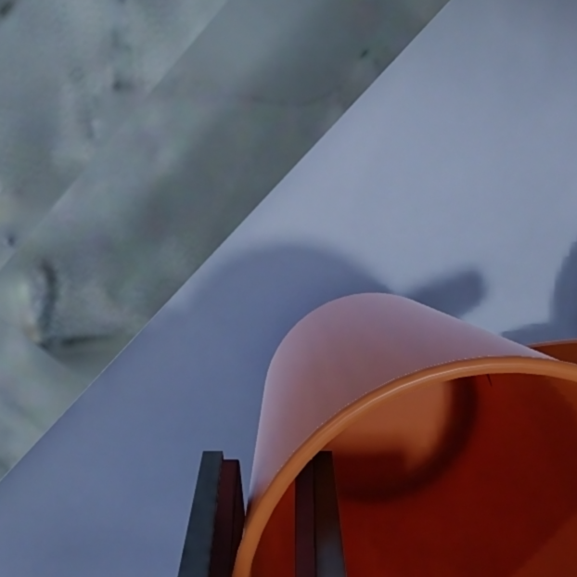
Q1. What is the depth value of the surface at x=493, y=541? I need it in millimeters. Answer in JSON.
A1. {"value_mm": 161}

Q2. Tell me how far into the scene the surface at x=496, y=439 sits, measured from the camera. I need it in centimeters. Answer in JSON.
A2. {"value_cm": 18.0}

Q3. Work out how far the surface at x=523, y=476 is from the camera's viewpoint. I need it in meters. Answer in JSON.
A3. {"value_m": 0.163}

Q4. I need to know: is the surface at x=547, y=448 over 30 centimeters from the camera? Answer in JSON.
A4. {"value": false}

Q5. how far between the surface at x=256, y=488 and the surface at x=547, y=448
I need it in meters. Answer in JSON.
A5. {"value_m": 0.084}

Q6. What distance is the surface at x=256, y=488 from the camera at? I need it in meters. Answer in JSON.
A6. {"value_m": 0.106}

